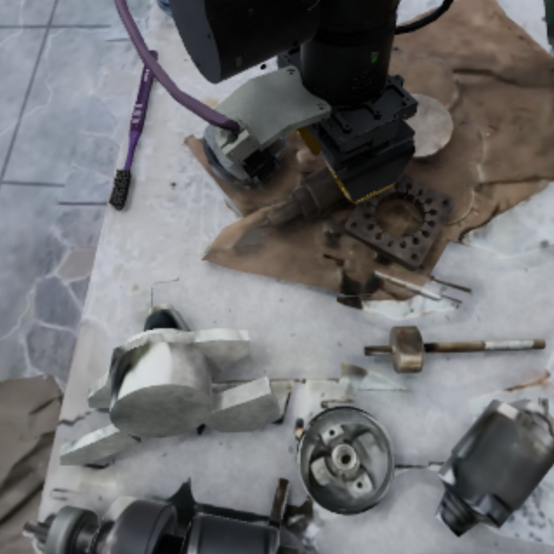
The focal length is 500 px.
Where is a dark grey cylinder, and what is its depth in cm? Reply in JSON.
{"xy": [504, 469], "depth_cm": 31.7}
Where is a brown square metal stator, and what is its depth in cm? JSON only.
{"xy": [415, 250], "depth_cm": 40.5}
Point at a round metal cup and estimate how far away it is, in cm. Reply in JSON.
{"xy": [365, 459], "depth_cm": 37.0}
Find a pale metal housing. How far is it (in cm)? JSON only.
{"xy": [160, 405], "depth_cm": 34.3}
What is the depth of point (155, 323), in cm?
39.6
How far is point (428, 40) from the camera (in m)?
0.49
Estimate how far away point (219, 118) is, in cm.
29.1
